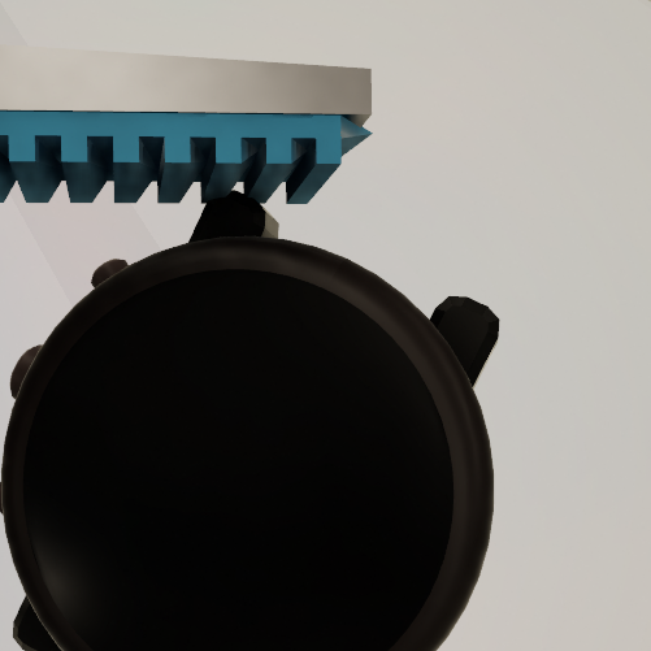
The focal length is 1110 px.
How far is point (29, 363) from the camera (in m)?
0.106
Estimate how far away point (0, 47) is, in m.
0.085
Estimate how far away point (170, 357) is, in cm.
9.6
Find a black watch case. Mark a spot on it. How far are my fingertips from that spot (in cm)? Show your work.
Where the fingertips would meet: at (251, 545), depth ≈ 9.0 cm
Black watch case: at (286, 580), depth ≈ 9.5 cm
Ahead = object depth − fingertip depth = 9.5 − 9.0 = 0.5 cm
Right of the fingertips ≈ 0.3 cm
Down from the fingertips ≈ 0.3 cm
Straight-line distance = √(ahead² + right² + down²) = √(0.5² + 0.3² + 0.3²) = 0.7 cm
